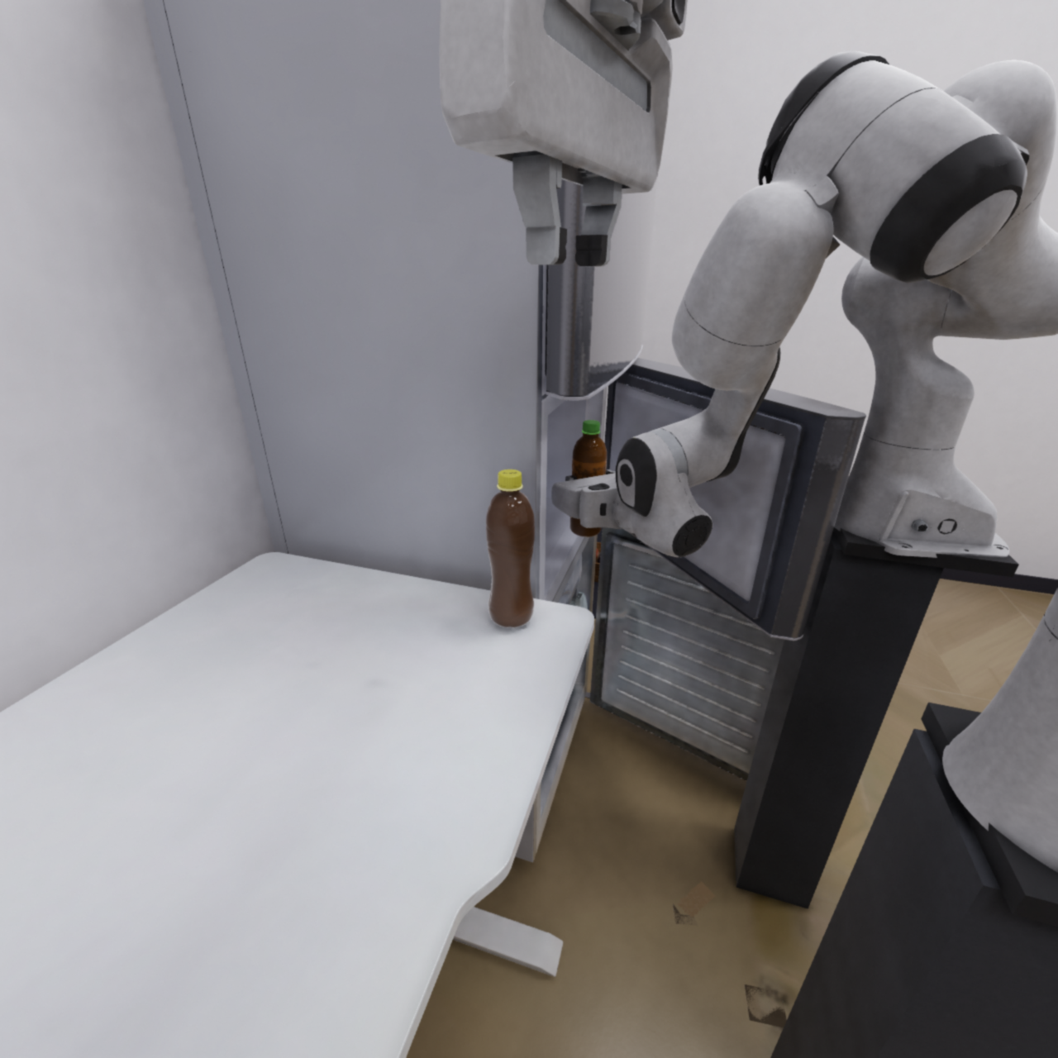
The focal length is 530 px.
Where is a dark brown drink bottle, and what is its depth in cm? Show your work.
Pixel: (517, 518)
Endpoints: (488, 556), (532, 556)
Size in the image = 532 - 488 = 44 px
Real size ≈ 5.7 cm
Depth = focal length · real size / size in the image = 530 · 5.7 / 44 = 68.7 cm
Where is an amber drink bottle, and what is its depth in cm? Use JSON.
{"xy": [583, 467], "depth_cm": 93.7}
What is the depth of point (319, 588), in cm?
83.2
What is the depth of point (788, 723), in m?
0.923
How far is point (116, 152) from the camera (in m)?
0.647
